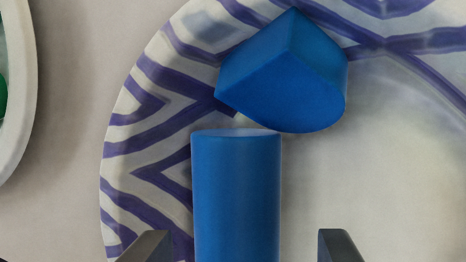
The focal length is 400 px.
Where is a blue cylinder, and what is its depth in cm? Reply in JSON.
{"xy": [253, 222], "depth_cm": 12.1}
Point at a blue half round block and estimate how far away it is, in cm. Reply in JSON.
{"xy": [273, 72], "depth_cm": 10.0}
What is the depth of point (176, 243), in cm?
14.8
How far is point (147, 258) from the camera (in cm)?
7.1
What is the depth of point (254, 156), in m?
0.117
